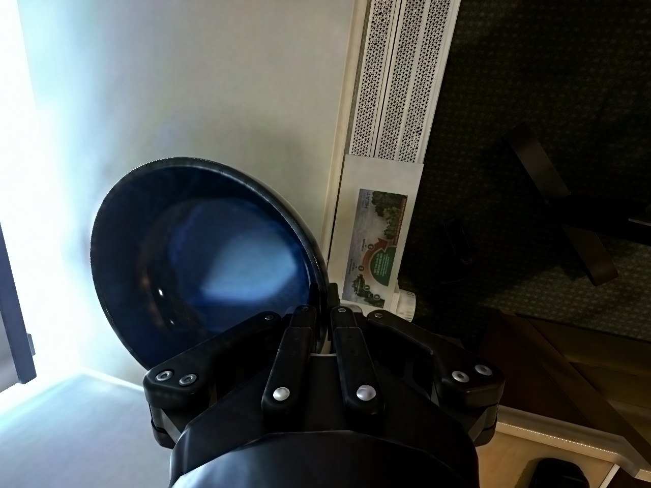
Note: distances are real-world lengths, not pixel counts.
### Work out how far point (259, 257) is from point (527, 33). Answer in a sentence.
The actual distance between point (259, 257) and point (527, 33) is close to 43.9 inches.

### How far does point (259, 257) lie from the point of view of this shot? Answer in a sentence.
The photo places point (259, 257) at a depth of 8.9 inches.

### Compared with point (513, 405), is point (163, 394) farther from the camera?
no

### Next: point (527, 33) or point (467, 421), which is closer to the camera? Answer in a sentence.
Of point (527, 33) and point (467, 421), nearest the camera position is point (467, 421).

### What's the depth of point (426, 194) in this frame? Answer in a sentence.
Relative to the camera, point (426, 194) sits at a depth of 38.1 inches.

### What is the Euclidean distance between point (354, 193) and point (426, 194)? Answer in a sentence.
The distance separating point (354, 193) and point (426, 194) is roughly 25.8 inches.

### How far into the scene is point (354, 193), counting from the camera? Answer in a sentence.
The depth at point (354, 193) is 16.4 inches.

